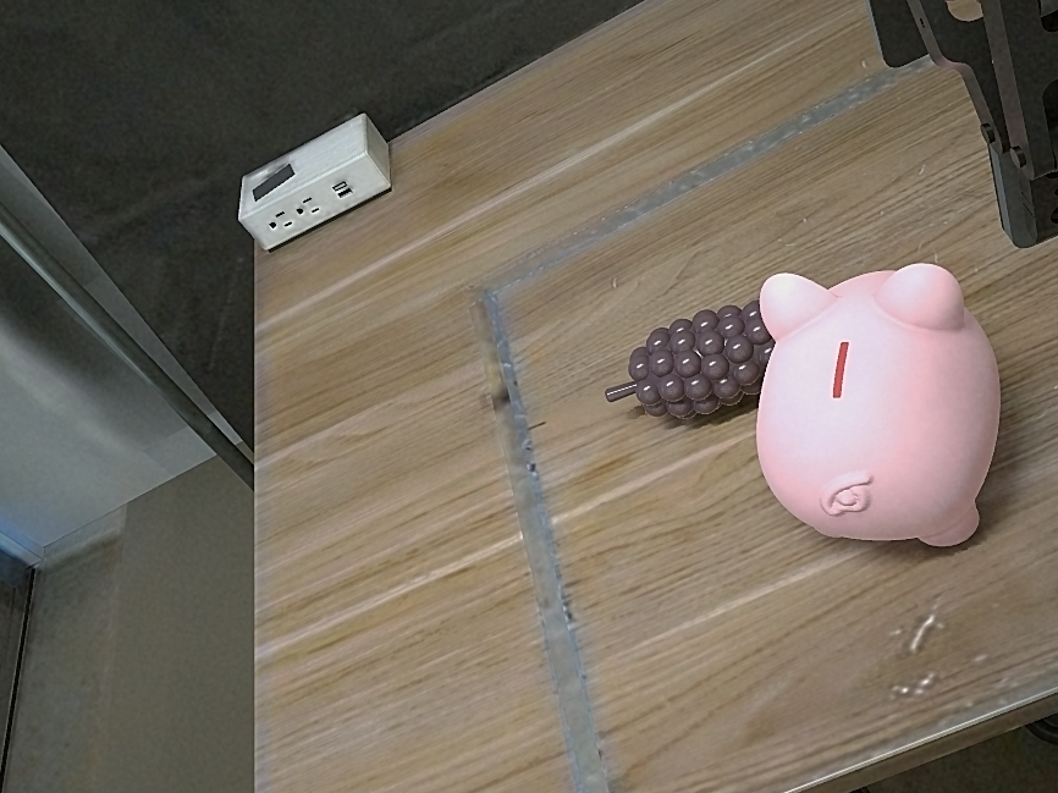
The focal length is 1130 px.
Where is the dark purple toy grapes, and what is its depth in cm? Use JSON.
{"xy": [689, 370], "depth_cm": 67.8}
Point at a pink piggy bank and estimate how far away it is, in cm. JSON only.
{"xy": [849, 433], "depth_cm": 53.9}
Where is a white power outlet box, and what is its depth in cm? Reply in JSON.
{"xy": [284, 204], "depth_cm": 103.4}
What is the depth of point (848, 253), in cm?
74.9
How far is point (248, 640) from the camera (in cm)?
202.4
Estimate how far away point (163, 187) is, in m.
1.088
